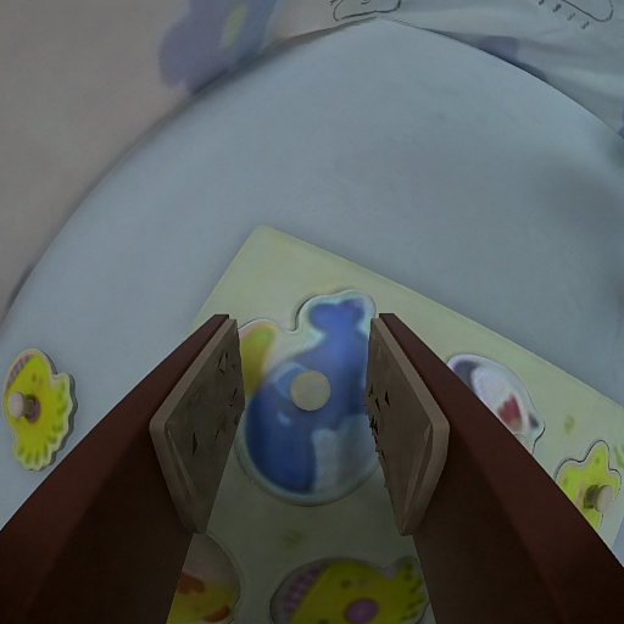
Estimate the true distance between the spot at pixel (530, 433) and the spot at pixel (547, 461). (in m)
0.016 metres.

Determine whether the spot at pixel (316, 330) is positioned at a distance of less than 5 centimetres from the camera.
No.

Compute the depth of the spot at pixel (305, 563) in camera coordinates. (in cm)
7.9 centimetres.

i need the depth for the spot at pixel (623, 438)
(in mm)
86 millimetres.

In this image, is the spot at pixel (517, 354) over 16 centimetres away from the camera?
No.

